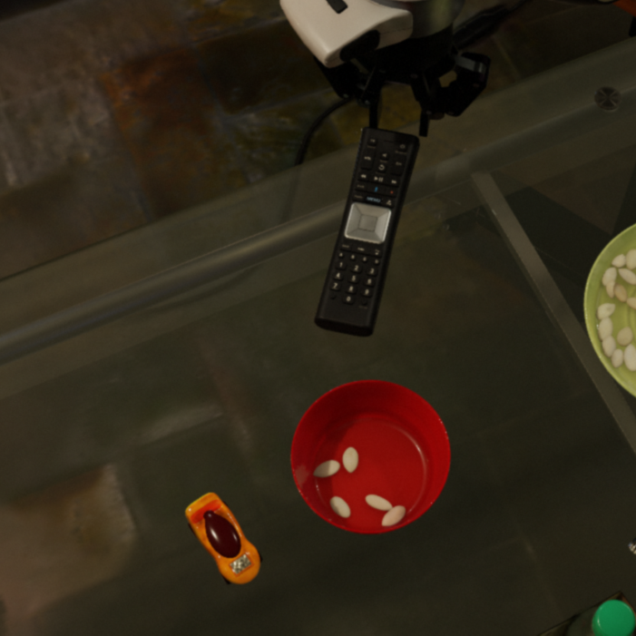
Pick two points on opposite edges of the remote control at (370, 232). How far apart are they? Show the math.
Physical size ~ 4.7 cm
Edge pixels: (340, 225), (394, 238)
Apparent size = sqrt((394 - 340)**2 + (238 - 225)**2) = 56 px
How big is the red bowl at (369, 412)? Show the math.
Physical size ~ 11.7 cm
Edge pixels: (314, 512), (426, 401)
Apparent size = sqrt((426 - 314)**2 + (512 - 401)**2) = 158 px
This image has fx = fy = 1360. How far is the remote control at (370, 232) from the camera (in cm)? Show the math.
Depth = focal length * physical size / apparent size = 1360 * 4.7 / 56 = 114.1 cm
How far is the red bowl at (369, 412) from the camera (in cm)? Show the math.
Depth = focal length * physical size / apparent size = 1360 * 11.7 / 158 = 100.7 cm
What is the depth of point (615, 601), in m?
0.849
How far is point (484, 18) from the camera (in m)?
2.194
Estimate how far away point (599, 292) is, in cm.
113.3
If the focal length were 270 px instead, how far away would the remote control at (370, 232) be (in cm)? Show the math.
Depth = focal length * physical size / apparent size = 270 * 4.7 / 56 = 22.7 cm
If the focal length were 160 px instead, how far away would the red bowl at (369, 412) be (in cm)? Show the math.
Depth = focal length * physical size / apparent size = 160 * 11.7 / 158 = 11.8 cm
